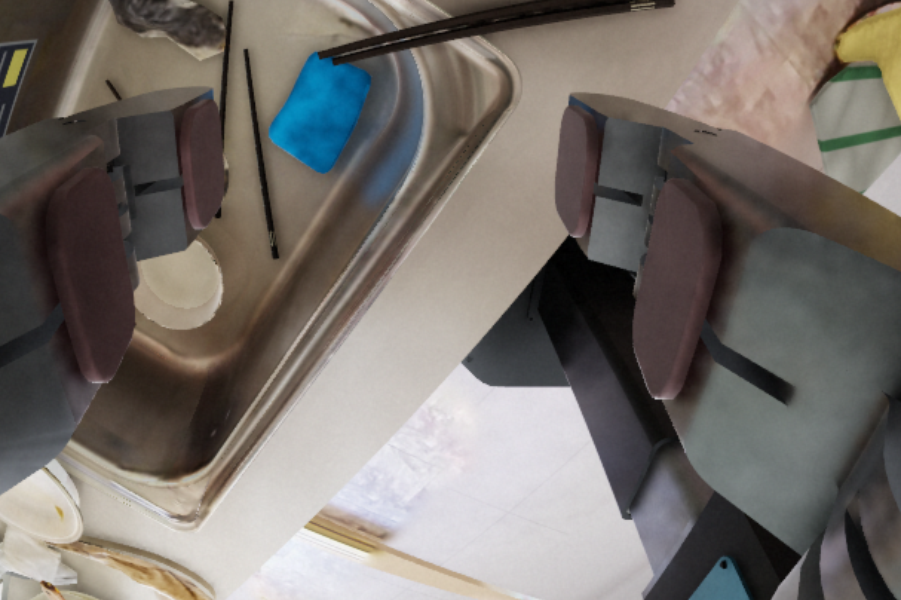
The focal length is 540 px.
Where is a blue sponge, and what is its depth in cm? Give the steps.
Location: (318, 137)
Opposite edges: (291, 93), (354, 128)
Apparent size = √((354 - 291)² + (128 - 93)²) = 72 px
True size ≈ 7.3 cm
Distance from the camera = focal length × true size / apparent size = 540 × 7.3 / 72 = 54.8 cm
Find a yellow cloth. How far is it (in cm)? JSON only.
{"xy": [894, 36], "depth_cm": 82.1}
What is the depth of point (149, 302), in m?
0.593
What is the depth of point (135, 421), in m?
0.562
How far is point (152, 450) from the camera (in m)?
0.536
